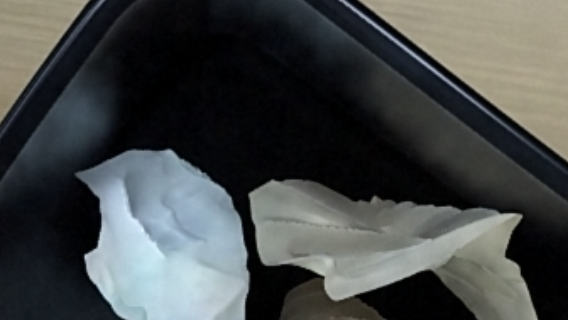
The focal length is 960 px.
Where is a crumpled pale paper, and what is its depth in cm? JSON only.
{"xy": [374, 237], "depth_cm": 24.5}
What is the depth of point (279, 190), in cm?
25.8
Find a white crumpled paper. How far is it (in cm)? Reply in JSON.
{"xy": [191, 283], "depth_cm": 25.3}
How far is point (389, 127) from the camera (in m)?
0.33
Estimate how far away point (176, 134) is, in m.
0.37
